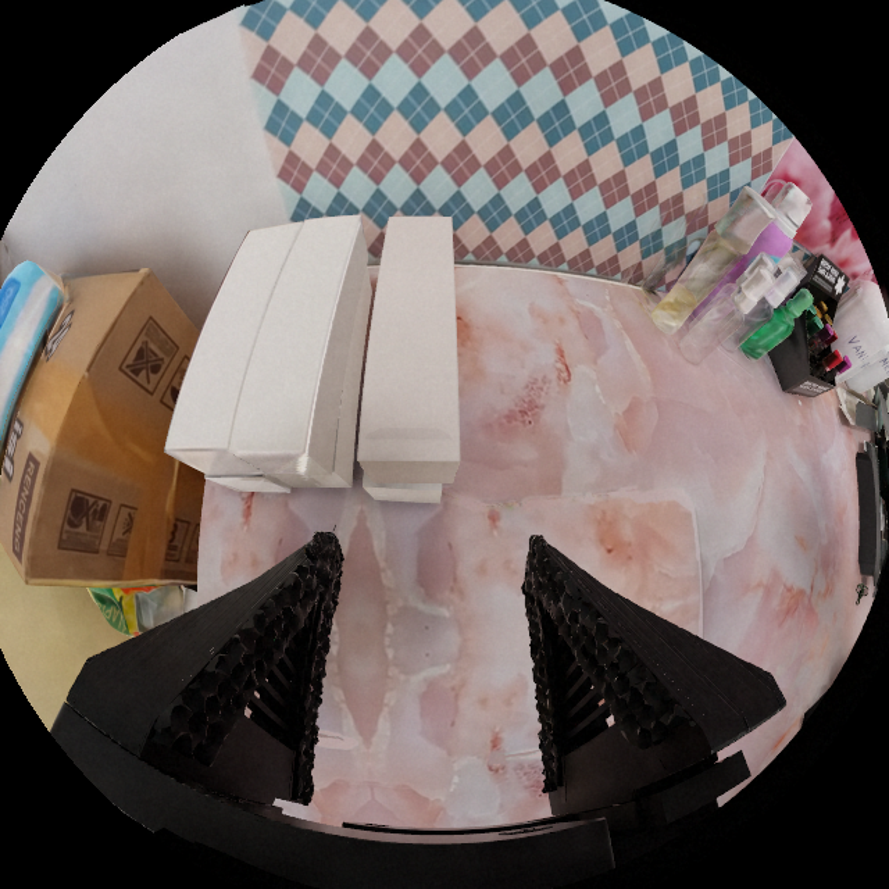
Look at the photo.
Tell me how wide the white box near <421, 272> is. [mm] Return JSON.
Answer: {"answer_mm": 40}
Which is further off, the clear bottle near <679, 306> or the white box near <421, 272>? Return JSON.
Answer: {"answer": "clear bottle"}
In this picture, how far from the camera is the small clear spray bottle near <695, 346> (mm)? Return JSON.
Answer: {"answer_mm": 238}
